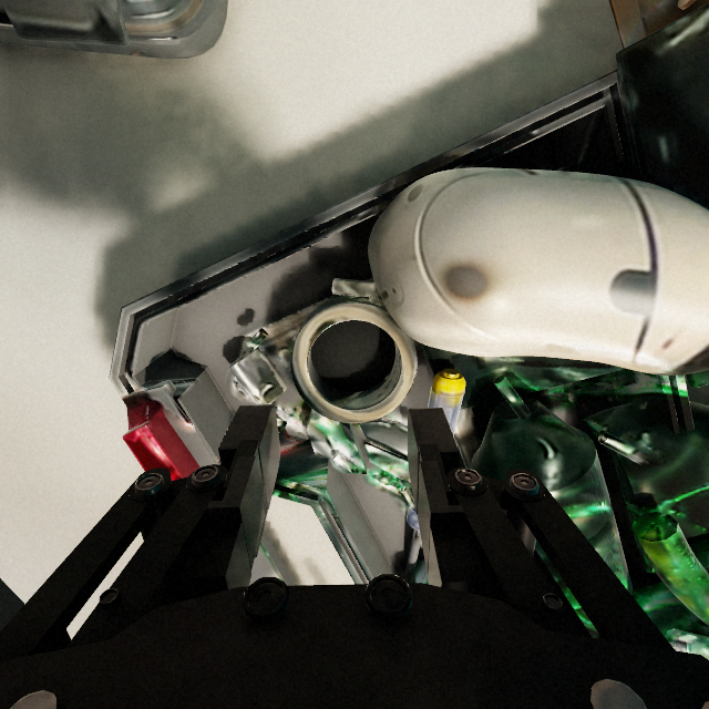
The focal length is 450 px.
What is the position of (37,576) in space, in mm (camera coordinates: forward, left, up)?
(244, 173, -121)

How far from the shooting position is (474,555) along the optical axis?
72 mm

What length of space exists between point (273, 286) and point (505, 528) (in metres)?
0.150

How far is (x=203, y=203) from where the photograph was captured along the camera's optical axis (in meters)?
0.191

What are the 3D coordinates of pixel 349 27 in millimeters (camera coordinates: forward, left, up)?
(174, 2, 127)

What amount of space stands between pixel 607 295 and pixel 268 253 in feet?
0.365

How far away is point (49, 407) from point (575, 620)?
0.233 m

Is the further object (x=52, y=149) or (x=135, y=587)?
(x=52, y=149)

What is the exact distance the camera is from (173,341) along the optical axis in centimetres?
20.2

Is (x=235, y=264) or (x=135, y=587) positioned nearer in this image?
(x=135, y=587)

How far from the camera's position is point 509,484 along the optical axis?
3.20 inches

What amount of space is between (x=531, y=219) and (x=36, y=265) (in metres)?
0.203

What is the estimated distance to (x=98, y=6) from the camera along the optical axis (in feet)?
0.413

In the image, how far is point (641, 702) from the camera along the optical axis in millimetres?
45

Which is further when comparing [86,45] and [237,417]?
[86,45]

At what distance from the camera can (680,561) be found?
6.65 inches

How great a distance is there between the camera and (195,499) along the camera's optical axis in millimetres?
78

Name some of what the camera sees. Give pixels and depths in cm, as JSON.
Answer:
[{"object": "shiny metal block", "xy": [253, 378], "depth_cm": 19.2}, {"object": "beige ring", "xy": [357, 409], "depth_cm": 18.2}]
